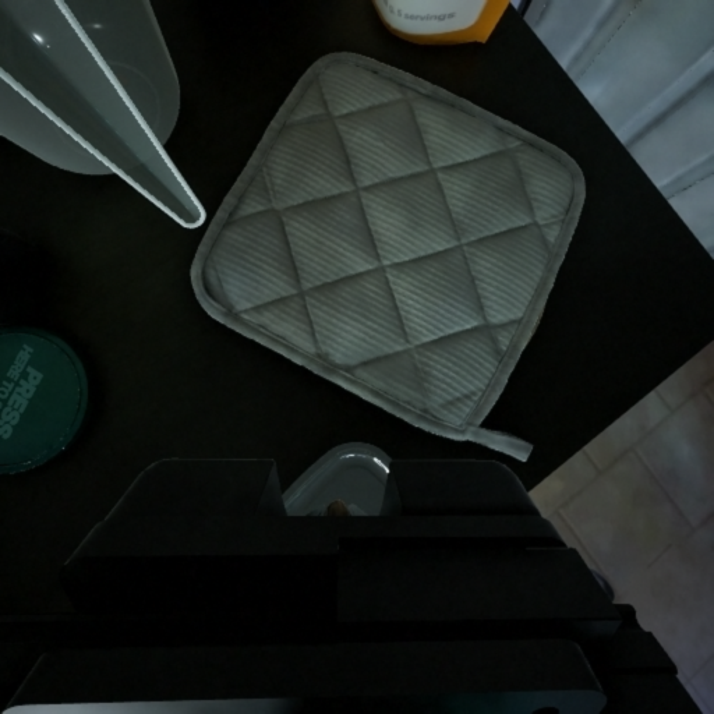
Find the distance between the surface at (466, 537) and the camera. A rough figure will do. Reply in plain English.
The surface at (466, 537) appears at a camera distance of 4cm.
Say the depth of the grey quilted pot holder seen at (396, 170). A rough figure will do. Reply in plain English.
From the lens, the grey quilted pot holder seen at (396, 170) is about 21cm away.
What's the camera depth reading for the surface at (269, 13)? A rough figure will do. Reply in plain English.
The z-distance from the camera to the surface at (269, 13) is 23cm.
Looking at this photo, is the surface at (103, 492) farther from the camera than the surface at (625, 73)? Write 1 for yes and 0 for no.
0
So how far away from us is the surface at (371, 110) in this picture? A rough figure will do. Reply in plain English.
As far as I can tell, the surface at (371, 110) is 21cm from the camera.
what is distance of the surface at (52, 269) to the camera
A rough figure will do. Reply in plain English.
In camera coordinates, the surface at (52, 269) has a depth of 21cm.
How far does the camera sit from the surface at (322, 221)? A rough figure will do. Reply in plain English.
The camera sees the surface at (322, 221) at a depth of 20cm.
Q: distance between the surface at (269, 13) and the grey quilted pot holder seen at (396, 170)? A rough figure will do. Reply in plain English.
The distance from the surface at (269, 13) to the grey quilted pot holder seen at (396, 170) is 16cm.
